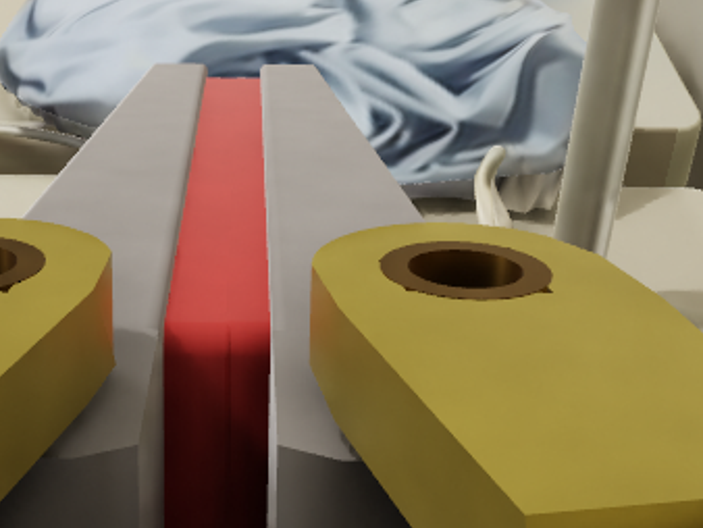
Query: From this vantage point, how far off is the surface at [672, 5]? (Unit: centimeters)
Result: approximately 95.8cm
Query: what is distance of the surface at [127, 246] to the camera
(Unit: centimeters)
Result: approximately 6.0cm
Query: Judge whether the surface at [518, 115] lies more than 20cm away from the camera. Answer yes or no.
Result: yes
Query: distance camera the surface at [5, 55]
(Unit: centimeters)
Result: approximately 49.9cm
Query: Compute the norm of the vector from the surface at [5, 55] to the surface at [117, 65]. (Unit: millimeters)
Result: approximately 68mm
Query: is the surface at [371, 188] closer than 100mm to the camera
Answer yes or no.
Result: yes
